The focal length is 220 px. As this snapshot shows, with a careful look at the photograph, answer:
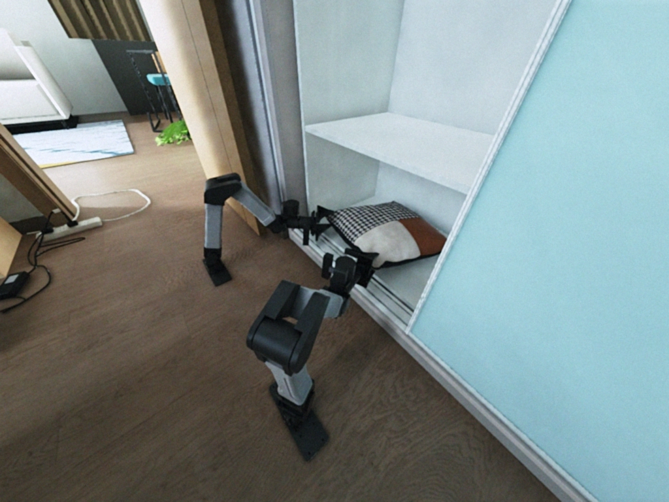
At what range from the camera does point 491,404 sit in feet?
1.74

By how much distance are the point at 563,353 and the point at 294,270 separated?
83.1cm

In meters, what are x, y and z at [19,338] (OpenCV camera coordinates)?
(-1.041, 0.291, 0.722)

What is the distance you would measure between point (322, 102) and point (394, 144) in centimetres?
35.4

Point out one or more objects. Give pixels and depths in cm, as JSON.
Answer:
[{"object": "power adapter", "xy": [12, 282], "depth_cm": 85.6}, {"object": "power strip", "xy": [86, 225], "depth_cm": 115.1}]

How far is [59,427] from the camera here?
1.822ft

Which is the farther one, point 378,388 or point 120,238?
point 120,238

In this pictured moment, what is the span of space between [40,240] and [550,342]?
6.387ft

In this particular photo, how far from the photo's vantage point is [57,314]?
0.79 m

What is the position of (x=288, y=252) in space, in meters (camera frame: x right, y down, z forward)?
(-0.223, 0.008, 1.059)

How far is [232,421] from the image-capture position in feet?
1.88

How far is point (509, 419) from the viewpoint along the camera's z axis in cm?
50.8

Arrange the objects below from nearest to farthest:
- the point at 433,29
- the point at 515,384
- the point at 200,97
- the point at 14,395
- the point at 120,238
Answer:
the point at 515,384
the point at 14,395
the point at 433,29
the point at 200,97
the point at 120,238

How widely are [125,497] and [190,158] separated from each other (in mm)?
2184

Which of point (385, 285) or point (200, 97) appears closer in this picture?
point (385, 285)

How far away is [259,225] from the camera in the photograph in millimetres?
1087

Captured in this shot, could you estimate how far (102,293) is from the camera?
0.86 m

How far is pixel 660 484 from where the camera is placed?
13.08 inches
